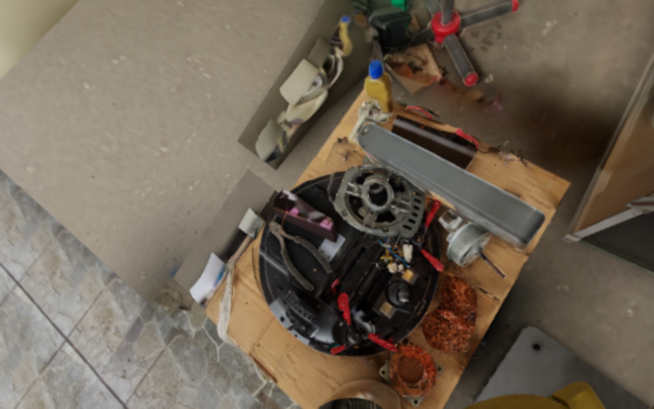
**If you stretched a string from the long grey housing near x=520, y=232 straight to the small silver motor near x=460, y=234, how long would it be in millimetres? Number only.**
99

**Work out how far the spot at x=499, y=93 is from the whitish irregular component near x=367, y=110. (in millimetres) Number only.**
779

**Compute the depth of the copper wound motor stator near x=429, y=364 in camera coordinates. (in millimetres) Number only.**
511

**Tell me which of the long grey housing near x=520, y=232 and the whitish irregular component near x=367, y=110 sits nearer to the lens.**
long grey housing

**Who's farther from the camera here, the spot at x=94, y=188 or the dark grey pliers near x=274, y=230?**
spot at x=94, y=188

